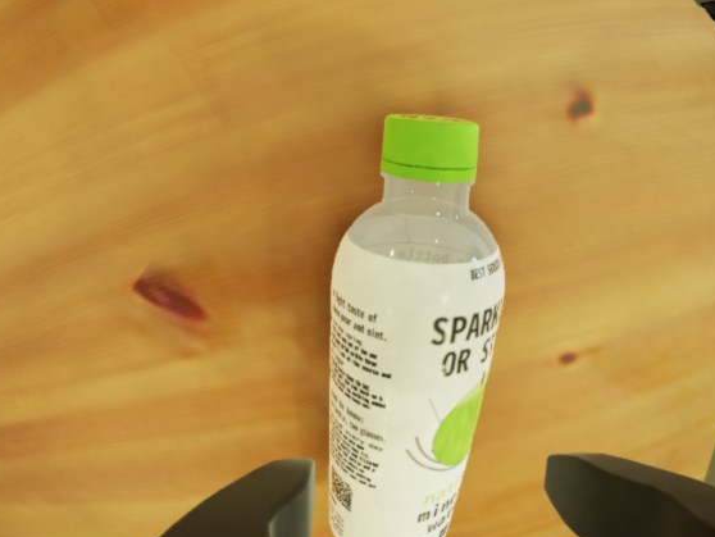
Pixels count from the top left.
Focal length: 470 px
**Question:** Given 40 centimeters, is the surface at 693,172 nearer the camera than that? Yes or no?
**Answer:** yes

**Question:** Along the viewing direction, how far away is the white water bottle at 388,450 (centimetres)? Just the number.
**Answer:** 15.7

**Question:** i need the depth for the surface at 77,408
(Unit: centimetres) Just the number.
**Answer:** 22.4

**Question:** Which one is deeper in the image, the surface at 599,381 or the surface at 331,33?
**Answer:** surface at 599,381

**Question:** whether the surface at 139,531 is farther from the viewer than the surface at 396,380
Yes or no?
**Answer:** yes

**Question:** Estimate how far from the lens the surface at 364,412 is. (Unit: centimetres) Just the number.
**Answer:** 15.6

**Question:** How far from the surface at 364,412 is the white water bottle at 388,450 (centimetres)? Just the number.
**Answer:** 1.7

